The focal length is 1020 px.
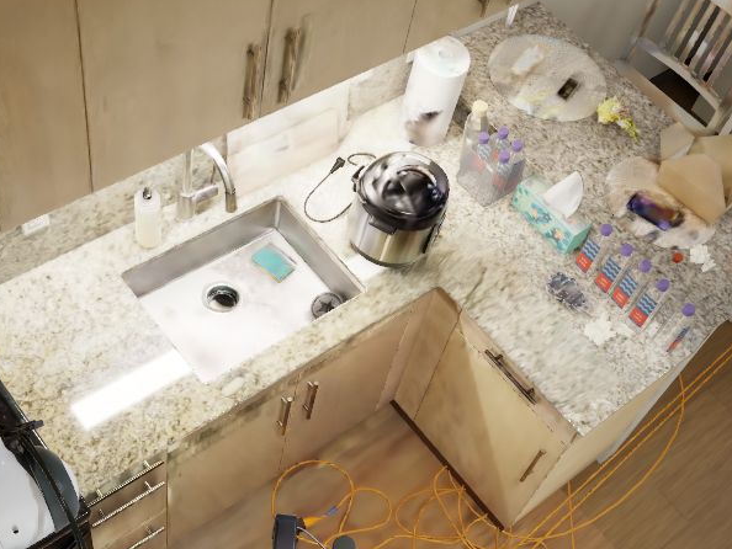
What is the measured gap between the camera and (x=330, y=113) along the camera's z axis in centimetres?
291.5

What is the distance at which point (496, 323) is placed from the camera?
2754 millimetres

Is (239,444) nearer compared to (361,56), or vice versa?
(361,56)

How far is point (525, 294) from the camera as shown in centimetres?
282.7

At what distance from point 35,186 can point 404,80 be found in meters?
1.495

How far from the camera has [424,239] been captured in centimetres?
272.5

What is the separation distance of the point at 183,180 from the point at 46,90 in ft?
2.973

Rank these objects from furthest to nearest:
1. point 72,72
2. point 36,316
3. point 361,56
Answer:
point 36,316
point 361,56
point 72,72

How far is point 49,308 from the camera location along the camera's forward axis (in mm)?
2559

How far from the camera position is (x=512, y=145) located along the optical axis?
2885 mm

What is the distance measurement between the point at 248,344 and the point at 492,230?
772 millimetres

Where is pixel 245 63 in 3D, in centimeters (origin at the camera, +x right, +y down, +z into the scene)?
(-24.1, -42.4, 207.1)

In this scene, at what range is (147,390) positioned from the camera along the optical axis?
97.20 inches

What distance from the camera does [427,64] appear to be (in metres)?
2.878

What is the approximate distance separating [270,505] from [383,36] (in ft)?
5.261

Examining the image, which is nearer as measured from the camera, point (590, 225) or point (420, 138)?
point (590, 225)

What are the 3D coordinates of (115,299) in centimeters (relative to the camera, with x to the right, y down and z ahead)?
(-63.6, 6.4, 260.4)
